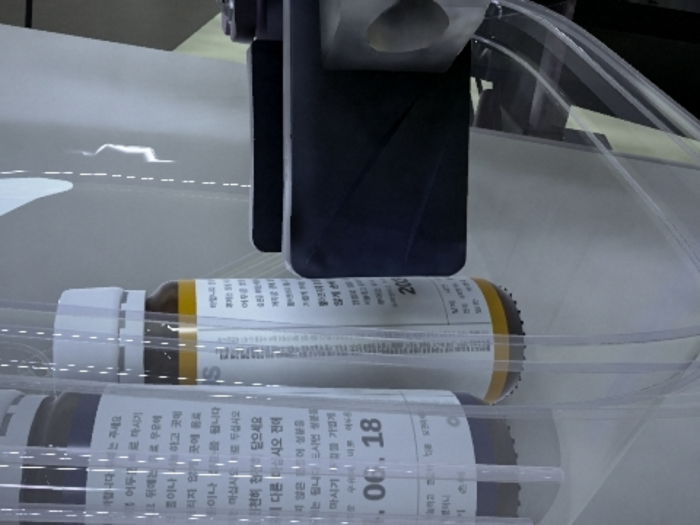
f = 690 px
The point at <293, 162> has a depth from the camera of 7.7 centimetres.
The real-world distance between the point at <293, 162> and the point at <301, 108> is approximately 0.6 centimetres.
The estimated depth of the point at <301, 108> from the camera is 7.7 centimetres.
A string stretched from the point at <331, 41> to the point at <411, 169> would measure 1.8 centimetres.
